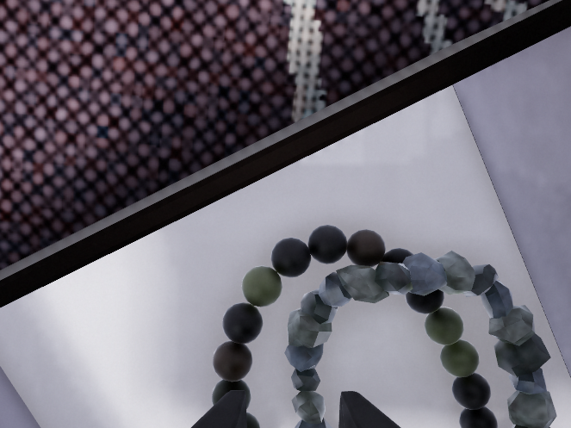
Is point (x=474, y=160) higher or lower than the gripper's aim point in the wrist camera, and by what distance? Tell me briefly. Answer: Point (x=474, y=160) is 1.6 inches up.
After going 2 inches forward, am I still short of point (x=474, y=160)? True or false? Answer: false
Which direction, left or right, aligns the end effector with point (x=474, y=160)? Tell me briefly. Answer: Right, that's it.
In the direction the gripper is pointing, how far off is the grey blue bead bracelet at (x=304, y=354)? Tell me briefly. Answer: Still 0.6 inches.
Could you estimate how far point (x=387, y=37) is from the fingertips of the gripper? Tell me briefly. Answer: Something like 3.0 inches.
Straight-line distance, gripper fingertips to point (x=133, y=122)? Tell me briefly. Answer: My estimate: 2.6 inches.
